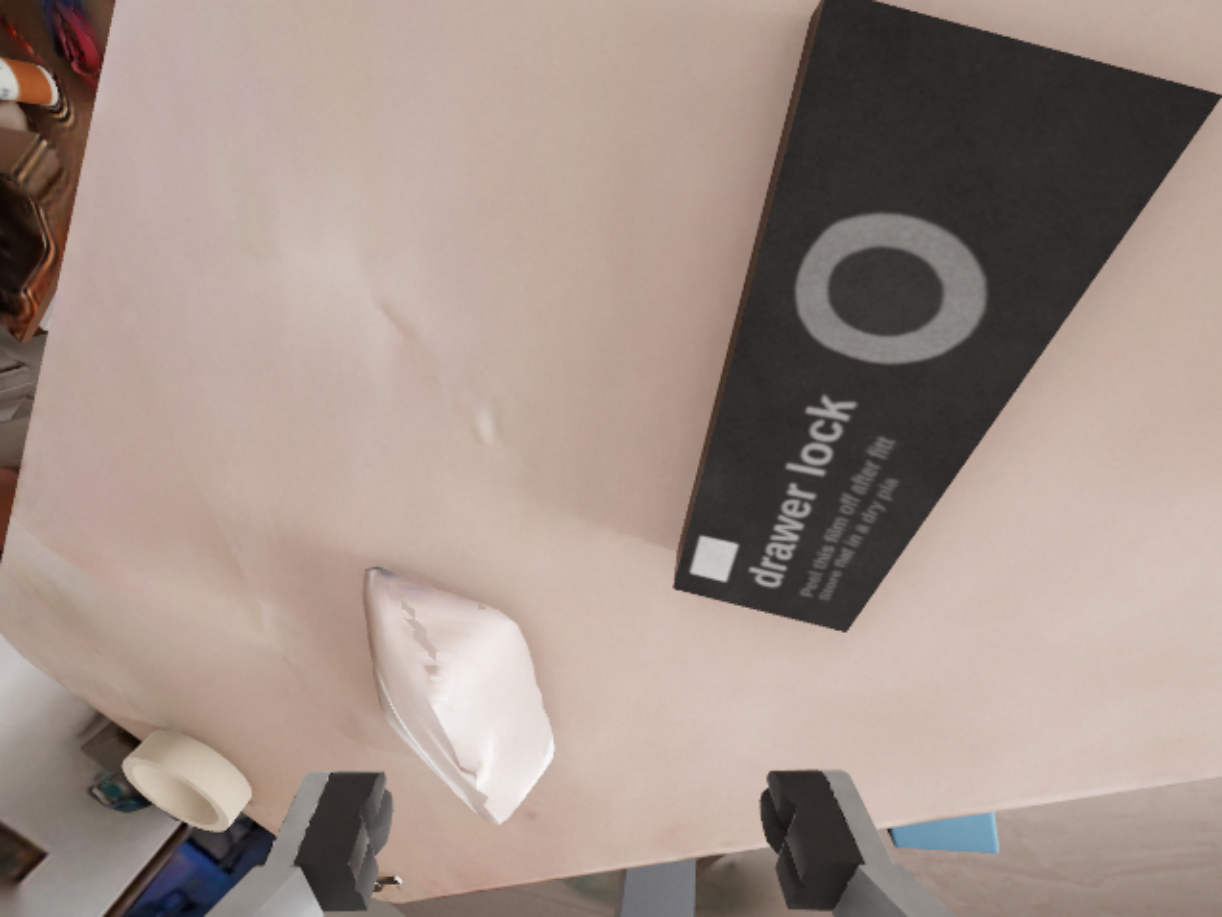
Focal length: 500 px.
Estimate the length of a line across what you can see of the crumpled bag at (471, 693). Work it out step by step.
True span ≈ 12.1 cm
Edges: (363, 585), (545, 767)
Apparent span = sqrt((545 - 363)^2 + (767 - 585)^2) = 257 px
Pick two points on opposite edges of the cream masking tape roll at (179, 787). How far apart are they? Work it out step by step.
True span ≈ 8.8 cm
Edges: (138, 746), (237, 812)
Apparent span = sqrt((237 - 138)^2 + (812 - 746)^2) = 119 px
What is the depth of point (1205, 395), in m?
0.120
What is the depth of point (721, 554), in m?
0.153
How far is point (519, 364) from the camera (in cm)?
16.2
